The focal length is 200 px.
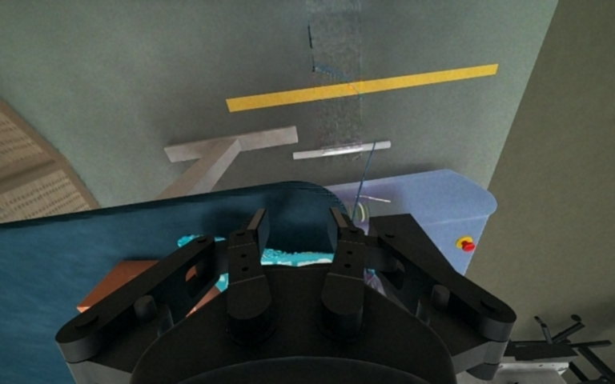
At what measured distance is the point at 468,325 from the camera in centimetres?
6.4

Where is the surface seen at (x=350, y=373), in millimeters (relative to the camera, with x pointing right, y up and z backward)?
(5, -22, -24)

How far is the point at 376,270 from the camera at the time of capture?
111 millimetres

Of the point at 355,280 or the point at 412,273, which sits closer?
the point at 355,280

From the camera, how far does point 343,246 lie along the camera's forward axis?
88 mm

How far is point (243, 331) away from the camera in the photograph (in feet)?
0.169

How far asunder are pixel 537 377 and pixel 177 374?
21.97 inches

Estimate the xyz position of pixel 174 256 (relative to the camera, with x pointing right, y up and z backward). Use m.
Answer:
(-0.060, -0.029, -0.089)

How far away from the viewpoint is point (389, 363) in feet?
0.158

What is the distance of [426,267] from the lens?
8.1cm

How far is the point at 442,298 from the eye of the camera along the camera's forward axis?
0.224ft

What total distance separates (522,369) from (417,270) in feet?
1.567

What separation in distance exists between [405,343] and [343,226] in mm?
71

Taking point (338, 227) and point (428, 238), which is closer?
point (338, 227)

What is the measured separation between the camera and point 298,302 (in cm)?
6.6

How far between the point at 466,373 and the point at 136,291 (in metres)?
0.496

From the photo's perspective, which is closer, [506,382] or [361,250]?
[361,250]
